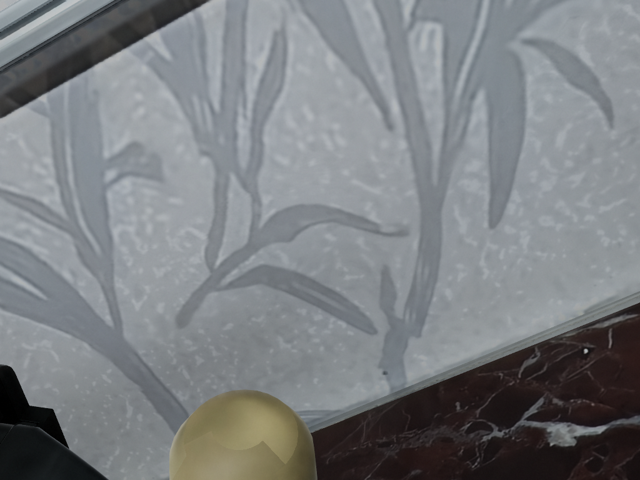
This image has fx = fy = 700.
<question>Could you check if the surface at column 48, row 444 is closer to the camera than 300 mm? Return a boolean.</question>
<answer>True</answer>
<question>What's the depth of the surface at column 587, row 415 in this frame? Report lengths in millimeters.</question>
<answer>470 mm from the camera.</answer>
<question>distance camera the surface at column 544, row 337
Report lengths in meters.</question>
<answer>Estimated at 0.600 m.</answer>
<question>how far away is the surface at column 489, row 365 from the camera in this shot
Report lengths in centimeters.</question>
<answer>It's roughly 56.2 cm from the lens.</answer>
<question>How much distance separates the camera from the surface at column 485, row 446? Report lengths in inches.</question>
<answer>I'd say 19.3 in.</answer>
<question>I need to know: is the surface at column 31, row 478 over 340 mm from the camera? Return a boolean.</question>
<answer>False</answer>
